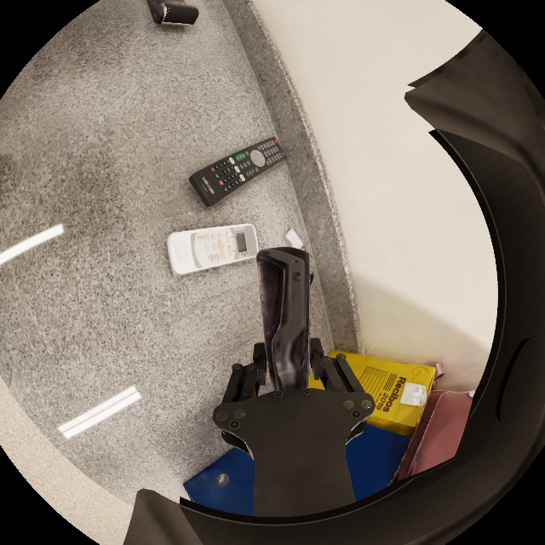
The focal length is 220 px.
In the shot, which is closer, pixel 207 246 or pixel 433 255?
pixel 207 246

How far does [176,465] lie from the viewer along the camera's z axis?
0.233 m

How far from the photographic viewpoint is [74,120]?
0.497 feet

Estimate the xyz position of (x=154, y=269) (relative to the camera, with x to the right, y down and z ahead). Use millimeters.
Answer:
(-144, -4, 245)

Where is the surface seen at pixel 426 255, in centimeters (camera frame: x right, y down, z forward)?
(25.8, -2.8, 31.0)

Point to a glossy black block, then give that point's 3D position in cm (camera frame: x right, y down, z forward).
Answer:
[275, 274], at (0.3, 0.2, 21.6)

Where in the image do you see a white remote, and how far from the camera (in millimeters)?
(218,248), 289 millimeters

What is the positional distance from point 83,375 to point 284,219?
0.399 m

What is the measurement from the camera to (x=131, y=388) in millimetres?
213

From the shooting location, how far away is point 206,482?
0.766 feet

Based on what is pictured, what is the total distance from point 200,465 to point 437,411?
0.385 metres

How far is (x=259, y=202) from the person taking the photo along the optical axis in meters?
0.360

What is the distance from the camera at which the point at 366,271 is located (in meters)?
0.403

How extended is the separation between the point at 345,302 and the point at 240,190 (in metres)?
0.302

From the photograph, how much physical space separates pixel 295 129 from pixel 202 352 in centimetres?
41.7

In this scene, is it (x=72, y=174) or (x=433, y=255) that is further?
(x=433, y=255)

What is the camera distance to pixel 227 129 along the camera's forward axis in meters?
0.314

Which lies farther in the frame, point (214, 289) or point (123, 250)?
point (214, 289)

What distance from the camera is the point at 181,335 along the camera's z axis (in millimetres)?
267

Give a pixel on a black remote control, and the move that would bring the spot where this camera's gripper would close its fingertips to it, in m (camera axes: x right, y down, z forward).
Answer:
(249, 164), offset (-0.047, -0.228, 0.148)
